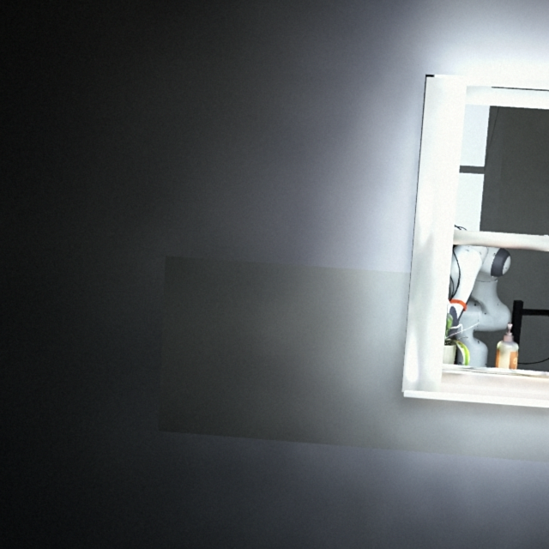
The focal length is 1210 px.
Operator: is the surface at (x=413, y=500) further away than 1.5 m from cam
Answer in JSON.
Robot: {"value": true}
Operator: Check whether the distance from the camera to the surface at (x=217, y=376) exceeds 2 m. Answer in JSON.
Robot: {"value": true}
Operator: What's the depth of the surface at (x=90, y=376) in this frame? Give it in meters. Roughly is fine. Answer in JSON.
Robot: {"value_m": 3.6}
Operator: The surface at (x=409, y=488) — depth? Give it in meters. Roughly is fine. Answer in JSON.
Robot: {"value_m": 3.6}
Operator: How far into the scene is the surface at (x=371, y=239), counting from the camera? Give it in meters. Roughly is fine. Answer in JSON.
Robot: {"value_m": 3.5}
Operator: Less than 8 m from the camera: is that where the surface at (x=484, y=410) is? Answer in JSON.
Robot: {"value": true}
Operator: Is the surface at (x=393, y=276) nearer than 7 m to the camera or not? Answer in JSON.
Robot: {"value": true}
